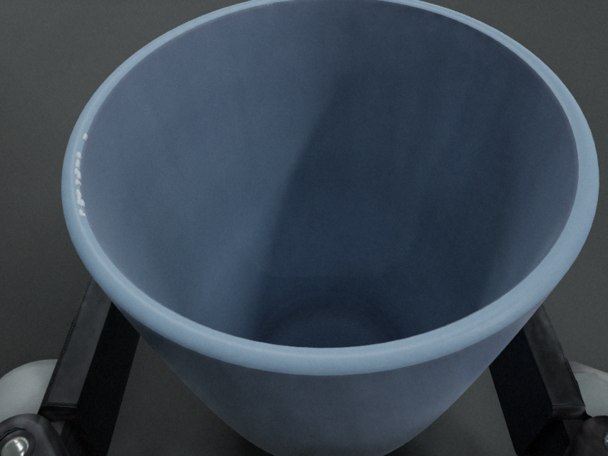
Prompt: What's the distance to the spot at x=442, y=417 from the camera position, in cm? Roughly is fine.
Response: 15 cm.

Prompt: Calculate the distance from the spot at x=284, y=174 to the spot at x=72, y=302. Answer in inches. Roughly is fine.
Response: 4 in.

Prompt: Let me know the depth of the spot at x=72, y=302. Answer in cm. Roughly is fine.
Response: 18 cm.

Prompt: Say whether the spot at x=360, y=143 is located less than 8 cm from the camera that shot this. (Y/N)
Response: N.

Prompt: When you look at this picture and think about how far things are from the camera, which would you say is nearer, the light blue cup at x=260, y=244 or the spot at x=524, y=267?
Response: The spot at x=524, y=267.

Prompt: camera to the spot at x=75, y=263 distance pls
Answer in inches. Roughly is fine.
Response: 8 in.

